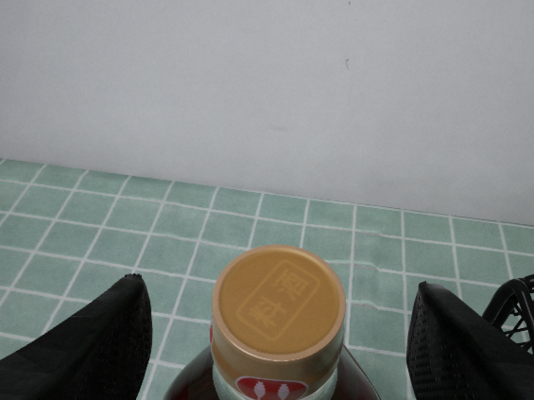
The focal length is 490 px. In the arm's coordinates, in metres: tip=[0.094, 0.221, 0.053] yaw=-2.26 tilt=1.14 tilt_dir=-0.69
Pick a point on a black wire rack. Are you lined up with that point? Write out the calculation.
Black wire rack: pixel (498, 304)
Where the gripper would land if it went straight down: (274, 393)
Error right in the picture: about 0.070 m
Error up in the picture: about 0.024 m
Picture right, in the arm's axes = (cos(yaw), sin(yaw)) = (cos(-2.26), sin(-2.26)) = (-0.636, -0.772)
Picture up, in the arm's axes = (-sin(yaw), cos(yaw)) = (0.772, -0.636)
Move = error right * picture right + error up * picture up = 0.070 * (-0.636, -0.772) + 0.024 * (0.772, -0.636) = (-0.026, -0.069) m
Target = tip + move = (0.094, 0.221) + (-0.026, -0.069) = (0.068, 0.152) m
Distance to move = sqrt((-0.026)^2 + (-0.069)^2) = 0.074 m
Lined up (within 0.02 m)? 0.074 >= 0.02, so no
